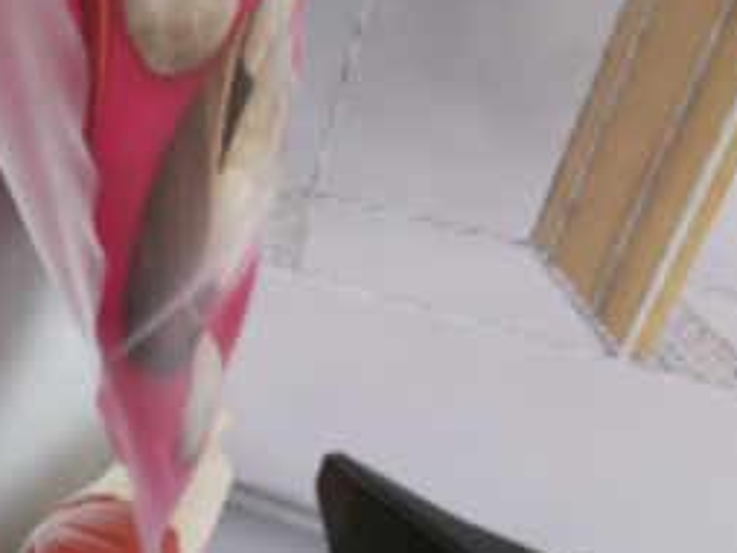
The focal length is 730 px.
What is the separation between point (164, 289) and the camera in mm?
128

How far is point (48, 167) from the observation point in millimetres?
84

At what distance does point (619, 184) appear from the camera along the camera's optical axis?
506 millimetres

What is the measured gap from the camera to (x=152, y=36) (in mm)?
89

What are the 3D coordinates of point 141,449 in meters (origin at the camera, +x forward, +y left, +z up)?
(0.149, 0.049, -0.037)

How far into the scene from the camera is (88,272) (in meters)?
0.086

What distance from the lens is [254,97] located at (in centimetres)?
12.8

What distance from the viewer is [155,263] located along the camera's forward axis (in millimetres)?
119

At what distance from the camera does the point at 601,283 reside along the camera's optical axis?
0.492 meters

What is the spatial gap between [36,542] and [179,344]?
0.403 ft

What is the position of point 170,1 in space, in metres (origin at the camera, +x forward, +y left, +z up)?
(0.088, 0.026, 0.035)

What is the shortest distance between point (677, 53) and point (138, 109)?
43.6cm

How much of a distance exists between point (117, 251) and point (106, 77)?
0.031 m

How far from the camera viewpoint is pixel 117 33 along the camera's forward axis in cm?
8.2

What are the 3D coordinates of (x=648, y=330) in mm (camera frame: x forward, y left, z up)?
(439, -115, -24)
